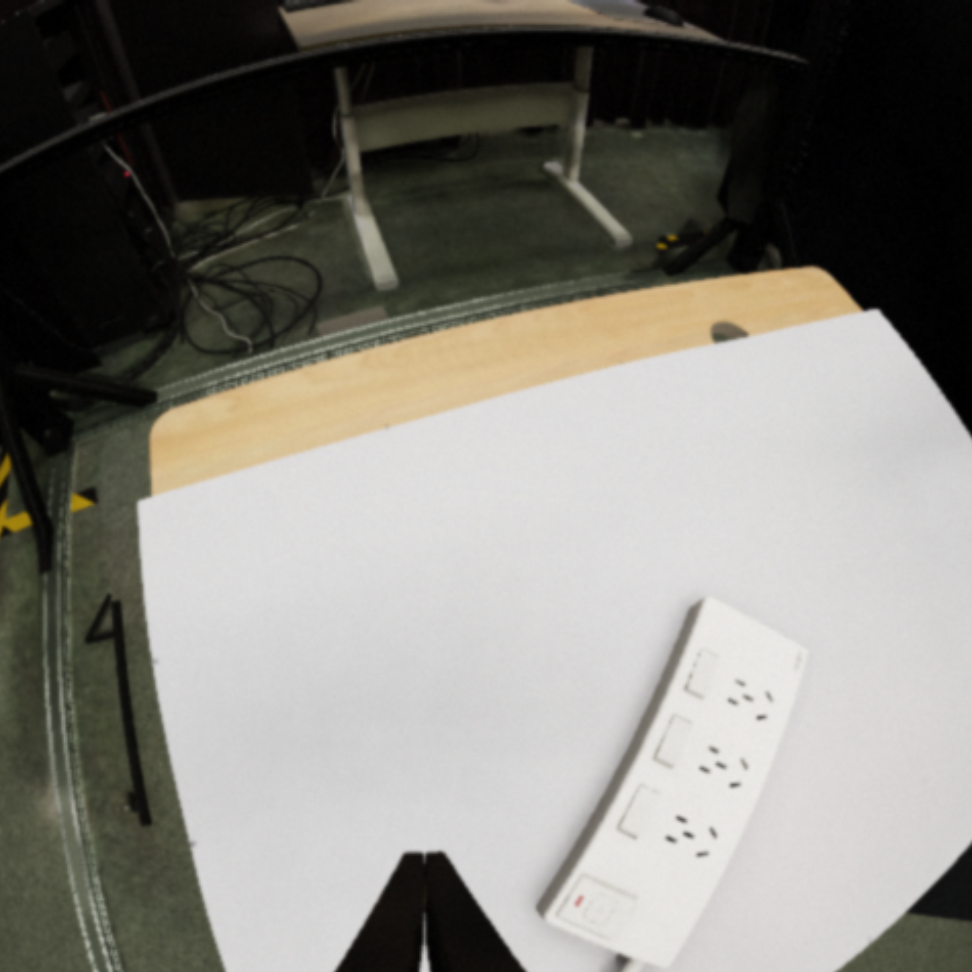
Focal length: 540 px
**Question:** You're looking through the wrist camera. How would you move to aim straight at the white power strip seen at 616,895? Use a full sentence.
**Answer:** To aim the arm at the white power strip seen at 616,895, jog it 0.108 meters right and 0.153 meters down.

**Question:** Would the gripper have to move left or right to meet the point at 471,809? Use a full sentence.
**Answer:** To line up with the point at 471,809, the gripper must shift right.

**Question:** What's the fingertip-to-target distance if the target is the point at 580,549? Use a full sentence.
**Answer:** From the end effector fingertips to the point at 580,549 it is 0.278 meters.

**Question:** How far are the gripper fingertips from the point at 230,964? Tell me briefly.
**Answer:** Distance from the fingertips to the point at 230,964: 0.266 meters.

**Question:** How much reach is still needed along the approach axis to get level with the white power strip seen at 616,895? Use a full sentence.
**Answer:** The remaining forward travel before the fingers are even with the white power strip seen at 616,895 is 0.100 meters.

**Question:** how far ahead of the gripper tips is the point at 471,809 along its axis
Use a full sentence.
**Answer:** The forward offset of the point at 471,809 from the gripper's fingertips along the gripper's pointing direction is 0.160 meters.

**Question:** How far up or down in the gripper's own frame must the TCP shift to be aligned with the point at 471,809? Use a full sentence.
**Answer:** The gripper's vertical error to the point at 471,809, expressed in its own frame, is 0.129 meters down.

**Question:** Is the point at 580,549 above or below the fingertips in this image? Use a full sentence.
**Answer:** The point at 580,549 appears above the fingertips in the image.

